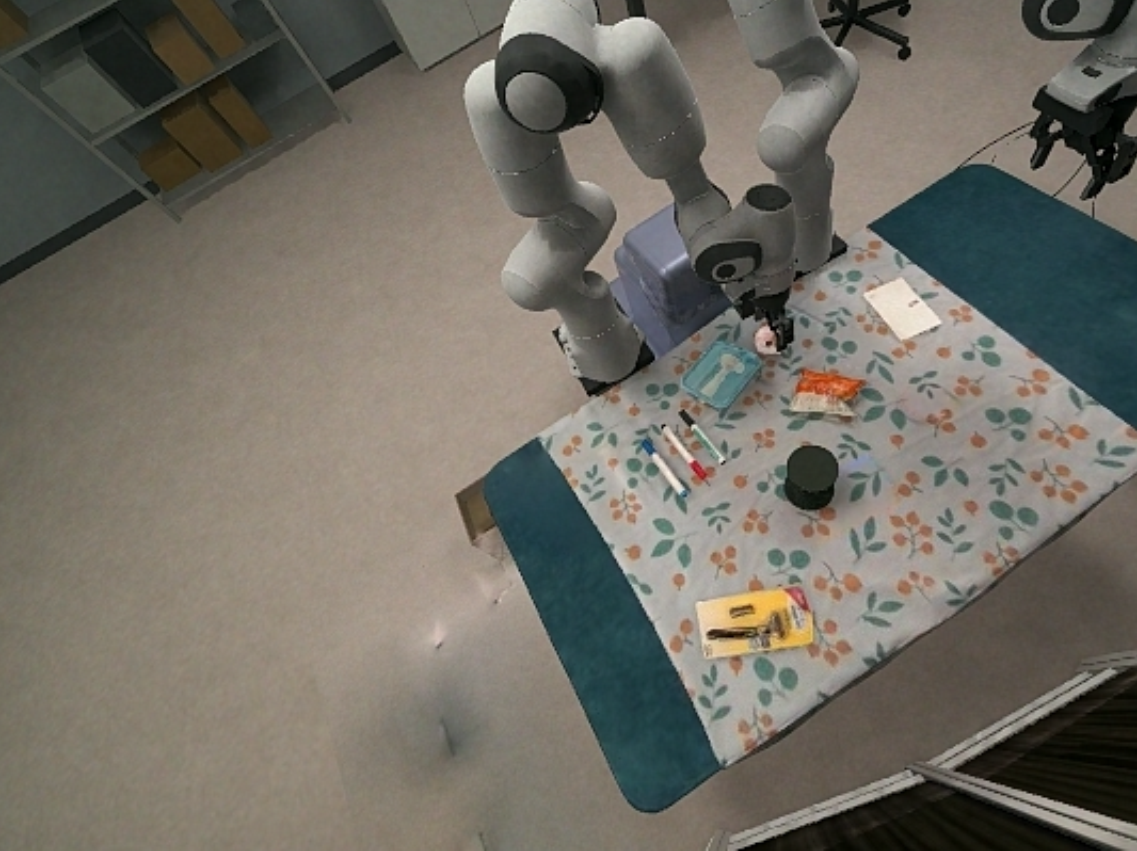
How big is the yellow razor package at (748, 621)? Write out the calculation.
True span ~ 18.8 cm
Edge pixels: (697, 630), (810, 612)
Span in pixels = sqrt((810 - 697)**2 + (630 - 612)**2) = 114 px
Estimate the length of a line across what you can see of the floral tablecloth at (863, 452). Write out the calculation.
True span ~ 86.7 cm
Edge pixels: (640, 599), (1023, 347)
Span in pixels = sqrt((1023 - 640)**2 + (599 - 347)**2) = 458 px
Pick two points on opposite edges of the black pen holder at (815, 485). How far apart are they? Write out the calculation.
True span ~ 11.9 cm
Edge pixels: (805, 509), (816, 445)
Span in pixels = sqrt((816 - 805)**2 + (509 - 445)**2) = 65 px
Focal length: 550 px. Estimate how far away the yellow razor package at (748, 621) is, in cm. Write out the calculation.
Depth = focal length * true span / span in pixels = 550 * 18.8 / 114 = 90.7 cm
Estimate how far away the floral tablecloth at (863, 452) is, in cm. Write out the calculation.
Depth = focal length * true span / span in pixels = 550 * 86.7 / 458 = 104.1 cm
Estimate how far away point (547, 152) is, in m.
0.74
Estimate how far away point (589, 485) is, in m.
1.11
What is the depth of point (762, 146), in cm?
93.1
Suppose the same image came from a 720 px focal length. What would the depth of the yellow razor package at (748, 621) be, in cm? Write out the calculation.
Depth = focal length * true span / span in pixels = 720 * 18.8 / 114 = 118.7 cm
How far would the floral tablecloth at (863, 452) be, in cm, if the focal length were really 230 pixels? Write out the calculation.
Depth = focal length * true span / span in pixels = 230 * 86.7 / 458 = 43.5 cm
